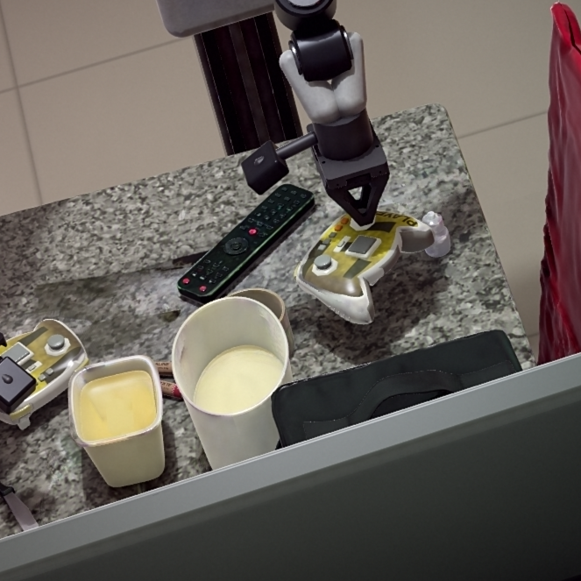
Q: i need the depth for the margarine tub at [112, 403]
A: 2.5 m.
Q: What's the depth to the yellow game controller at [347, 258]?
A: 2.5 m.
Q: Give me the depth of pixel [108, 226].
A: 2.8 m.
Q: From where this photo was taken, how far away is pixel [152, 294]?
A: 2.7 m.
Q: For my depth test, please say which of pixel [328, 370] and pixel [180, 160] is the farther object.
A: Pixel [180, 160].
